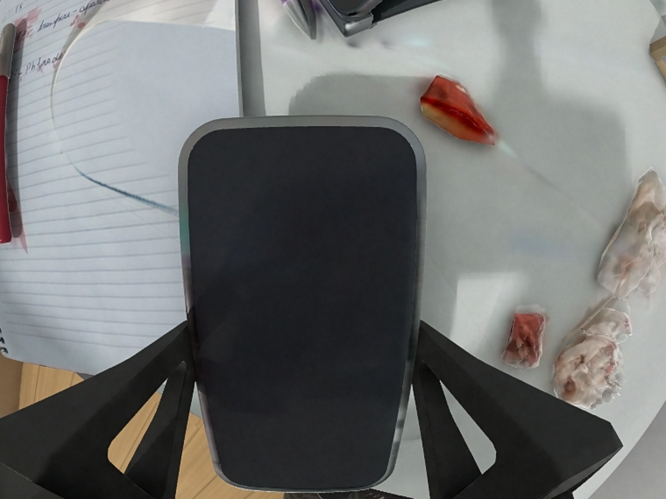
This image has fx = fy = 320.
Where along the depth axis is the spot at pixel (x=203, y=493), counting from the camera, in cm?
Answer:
114.3 cm
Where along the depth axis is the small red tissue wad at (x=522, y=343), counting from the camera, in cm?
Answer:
16.6 cm
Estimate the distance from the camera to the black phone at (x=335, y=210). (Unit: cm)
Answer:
9.3 cm
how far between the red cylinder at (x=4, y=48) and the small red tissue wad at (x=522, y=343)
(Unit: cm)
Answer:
36.6 cm
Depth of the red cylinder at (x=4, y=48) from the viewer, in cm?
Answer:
8.8 cm
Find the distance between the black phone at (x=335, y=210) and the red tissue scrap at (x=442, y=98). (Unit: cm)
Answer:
9.2 cm
